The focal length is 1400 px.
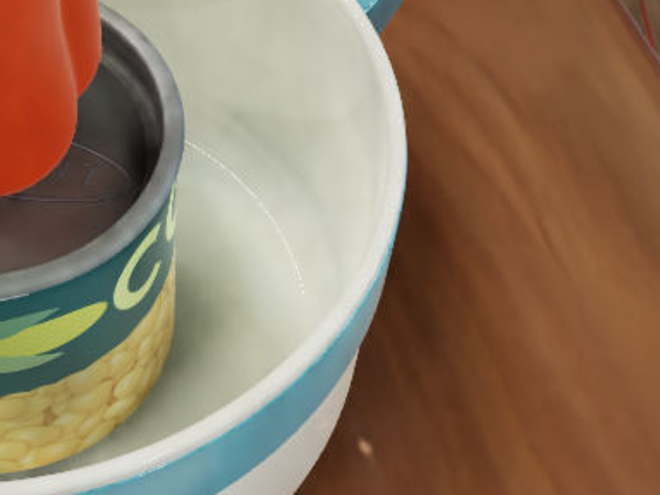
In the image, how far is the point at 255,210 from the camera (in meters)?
0.273

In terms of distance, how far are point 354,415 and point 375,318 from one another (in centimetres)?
2.1

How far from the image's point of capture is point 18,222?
0.208 m

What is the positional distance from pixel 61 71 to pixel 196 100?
9.5cm

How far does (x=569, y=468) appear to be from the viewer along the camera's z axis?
0.250 meters

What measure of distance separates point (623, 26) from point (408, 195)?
2.84 inches

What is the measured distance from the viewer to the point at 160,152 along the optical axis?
0.209 meters

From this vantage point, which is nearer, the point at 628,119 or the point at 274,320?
the point at 274,320

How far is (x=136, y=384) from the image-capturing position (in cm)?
23.7

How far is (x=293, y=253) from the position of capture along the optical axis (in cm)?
26.7

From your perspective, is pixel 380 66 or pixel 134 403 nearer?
pixel 380 66

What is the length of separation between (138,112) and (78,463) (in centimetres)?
6.2

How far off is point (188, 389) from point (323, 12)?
7.0 centimetres

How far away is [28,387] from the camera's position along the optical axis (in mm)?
213

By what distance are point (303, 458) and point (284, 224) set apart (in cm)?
6.2

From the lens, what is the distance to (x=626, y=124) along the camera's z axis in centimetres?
29.9

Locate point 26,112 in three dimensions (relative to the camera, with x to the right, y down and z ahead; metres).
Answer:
(-0.039, -0.017, 0.180)

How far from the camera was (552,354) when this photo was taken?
263mm

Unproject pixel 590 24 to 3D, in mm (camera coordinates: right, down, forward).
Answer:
(59, -50, 315)

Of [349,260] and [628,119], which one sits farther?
[628,119]

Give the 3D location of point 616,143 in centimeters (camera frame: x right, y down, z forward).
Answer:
(6.0, -2.2, 29.5)

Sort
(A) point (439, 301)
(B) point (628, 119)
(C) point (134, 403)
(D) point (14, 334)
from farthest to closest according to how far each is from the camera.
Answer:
(B) point (628, 119) → (A) point (439, 301) → (C) point (134, 403) → (D) point (14, 334)

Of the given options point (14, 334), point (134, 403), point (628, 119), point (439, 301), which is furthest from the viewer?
point (628, 119)
